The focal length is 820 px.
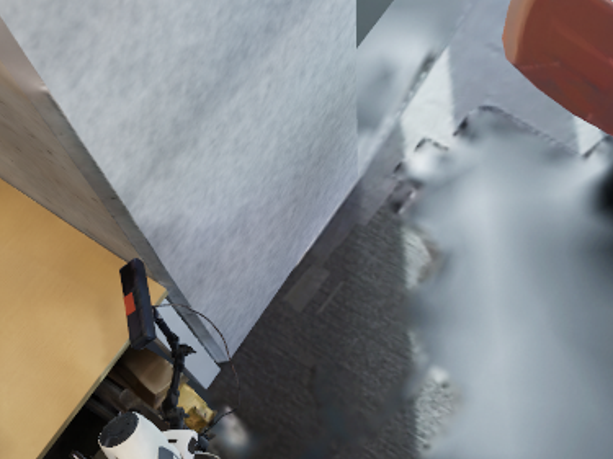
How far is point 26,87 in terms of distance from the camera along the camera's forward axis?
44.52 inches

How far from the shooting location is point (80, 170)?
1355 millimetres

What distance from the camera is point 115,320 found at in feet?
5.925

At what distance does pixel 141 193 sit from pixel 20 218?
54.4 cm

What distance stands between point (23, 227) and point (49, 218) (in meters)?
0.064

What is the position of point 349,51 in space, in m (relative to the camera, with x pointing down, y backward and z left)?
(-0.445, -2.076, -0.105)

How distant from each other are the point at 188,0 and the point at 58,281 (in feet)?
2.633

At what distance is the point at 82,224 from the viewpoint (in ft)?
5.936

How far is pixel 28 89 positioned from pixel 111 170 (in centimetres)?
28.2

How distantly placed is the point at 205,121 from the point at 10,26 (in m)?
0.603

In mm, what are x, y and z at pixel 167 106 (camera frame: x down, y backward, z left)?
(-215, -1448, 244)

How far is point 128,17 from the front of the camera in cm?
121.9

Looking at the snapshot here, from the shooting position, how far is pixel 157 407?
6.928ft

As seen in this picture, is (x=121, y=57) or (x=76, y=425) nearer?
(x=121, y=57)

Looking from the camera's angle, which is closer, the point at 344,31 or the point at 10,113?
the point at 10,113

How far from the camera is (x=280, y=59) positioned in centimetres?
174.7

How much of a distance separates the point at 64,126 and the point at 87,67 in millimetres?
99

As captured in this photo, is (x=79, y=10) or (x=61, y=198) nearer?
(x=79, y=10)

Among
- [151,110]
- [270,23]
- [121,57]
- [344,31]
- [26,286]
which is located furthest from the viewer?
[344,31]

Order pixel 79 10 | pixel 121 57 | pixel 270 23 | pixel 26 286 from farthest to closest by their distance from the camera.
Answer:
pixel 26 286, pixel 270 23, pixel 121 57, pixel 79 10

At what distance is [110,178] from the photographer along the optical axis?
1404 millimetres

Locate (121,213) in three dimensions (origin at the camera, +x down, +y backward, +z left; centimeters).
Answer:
(-3.0, -151.8, 34.2)

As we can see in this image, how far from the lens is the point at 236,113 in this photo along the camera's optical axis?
1.698m
